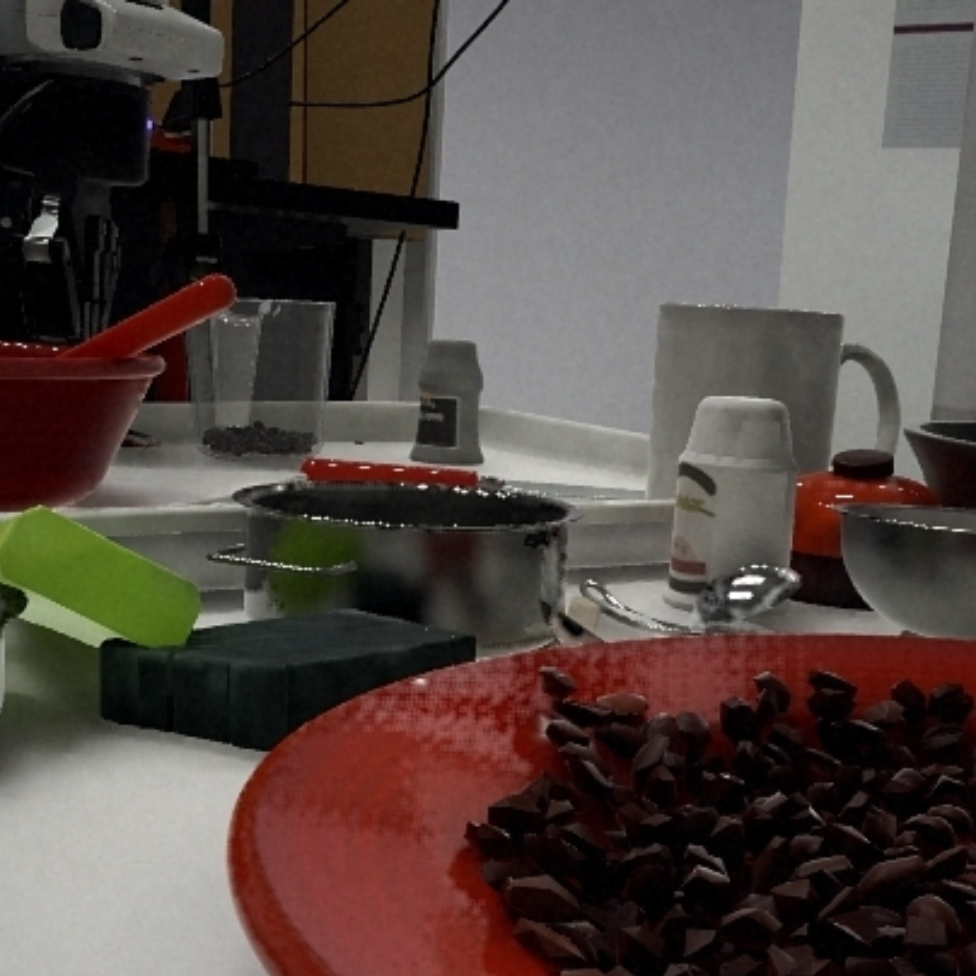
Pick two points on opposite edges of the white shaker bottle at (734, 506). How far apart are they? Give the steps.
Actual size ~ 3.9 cm
Edge pixels: (677, 499), (794, 514)
Size in the image = sqrt((794 - 677)**2 + (514 - 499)**2) = 118 px
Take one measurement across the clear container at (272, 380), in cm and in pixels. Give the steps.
Actual size ~ 7.3 cm
Edge pixels: (188, 376), (328, 384)
Size in the image = sqrt((328 - 188)**2 + (384 - 376)**2) = 140 px
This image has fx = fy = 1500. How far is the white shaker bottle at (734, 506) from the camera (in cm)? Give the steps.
Distance = focal length * actual size / size in the image = 1500 * 3.9 / 118 = 49.6 cm
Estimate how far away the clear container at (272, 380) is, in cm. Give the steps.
Distance = focal length * actual size / size in the image = 1500 * 7.3 / 140 = 78.2 cm
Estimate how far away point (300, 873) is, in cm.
18.4
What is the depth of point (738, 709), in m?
0.287
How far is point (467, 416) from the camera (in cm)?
86.6
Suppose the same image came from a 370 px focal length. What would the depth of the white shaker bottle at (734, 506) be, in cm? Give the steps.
Distance = focal length * actual size / size in the image = 370 * 3.9 / 118 = 12.2 cm
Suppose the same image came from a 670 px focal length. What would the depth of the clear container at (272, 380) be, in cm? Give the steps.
Distance = focal length * actual size / size in the image = 670 * 7.3 / 140 = 34.9 cm
